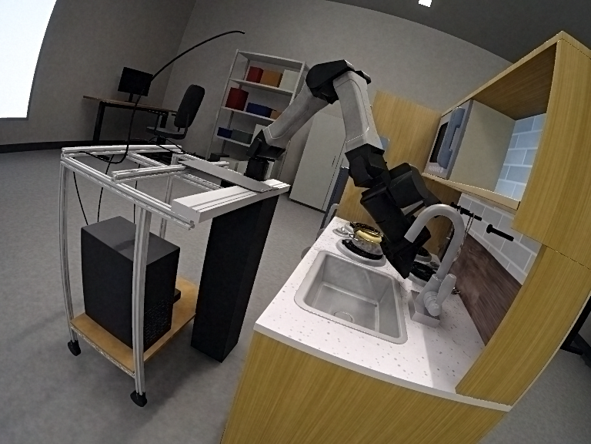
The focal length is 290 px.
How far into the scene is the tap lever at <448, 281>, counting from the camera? About 40.5 cm.
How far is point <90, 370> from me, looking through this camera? About 69.4 cm.
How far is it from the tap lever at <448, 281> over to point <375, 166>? About 24.9 cm.
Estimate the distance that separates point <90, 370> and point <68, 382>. About 9.7 cm.
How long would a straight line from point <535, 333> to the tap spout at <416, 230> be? About 25.4 cm.
